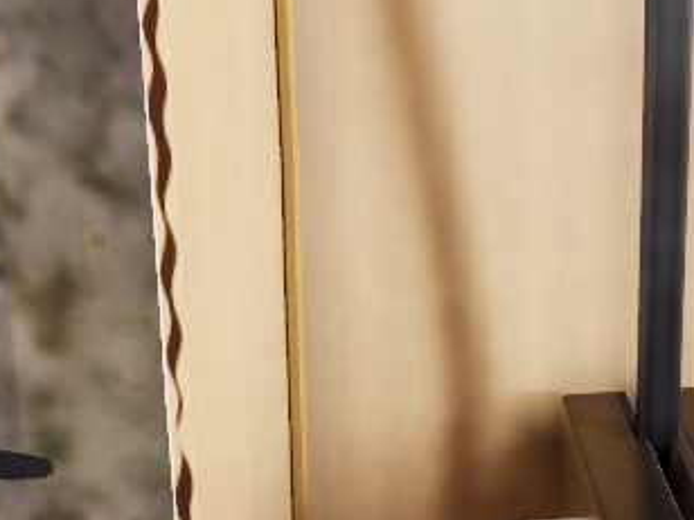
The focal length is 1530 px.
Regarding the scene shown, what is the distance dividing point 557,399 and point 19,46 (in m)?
0.070

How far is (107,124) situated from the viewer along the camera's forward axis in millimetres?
167

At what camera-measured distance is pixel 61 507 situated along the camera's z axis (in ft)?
0.591

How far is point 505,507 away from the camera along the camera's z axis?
17.7 centimetres

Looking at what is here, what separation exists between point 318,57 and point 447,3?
1.5cm

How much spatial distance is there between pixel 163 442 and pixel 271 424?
2.3 cm

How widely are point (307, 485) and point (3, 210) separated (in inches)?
1.75

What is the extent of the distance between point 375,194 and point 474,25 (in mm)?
21

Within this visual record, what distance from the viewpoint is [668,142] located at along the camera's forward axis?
0.142 m

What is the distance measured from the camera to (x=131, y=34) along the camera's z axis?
6.46 inches

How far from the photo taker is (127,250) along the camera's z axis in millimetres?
171

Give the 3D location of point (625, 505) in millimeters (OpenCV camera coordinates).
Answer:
(26, 23, 141)

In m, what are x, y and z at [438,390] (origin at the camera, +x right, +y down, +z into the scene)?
(0.010, 0.015, 0.173)

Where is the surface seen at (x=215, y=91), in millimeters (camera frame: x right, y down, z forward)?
(-11, -15, 134)

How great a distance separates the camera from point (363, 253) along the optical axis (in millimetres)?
168

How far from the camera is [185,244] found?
127 millimetres

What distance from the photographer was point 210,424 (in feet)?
0.445
